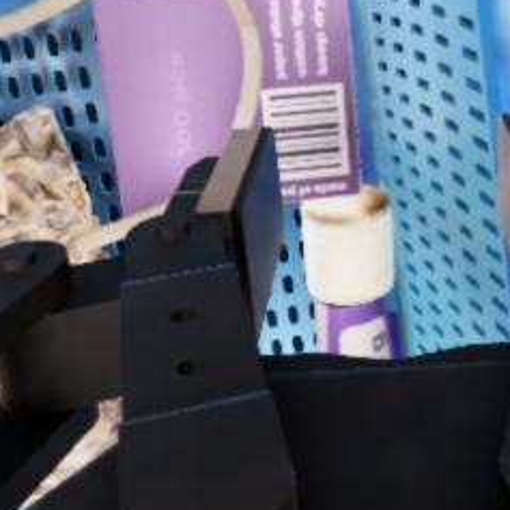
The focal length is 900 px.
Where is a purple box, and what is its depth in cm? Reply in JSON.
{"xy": [194, 74], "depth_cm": 24.8}
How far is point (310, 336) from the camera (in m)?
0.32
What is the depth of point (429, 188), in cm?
26.6
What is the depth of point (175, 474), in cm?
6.3
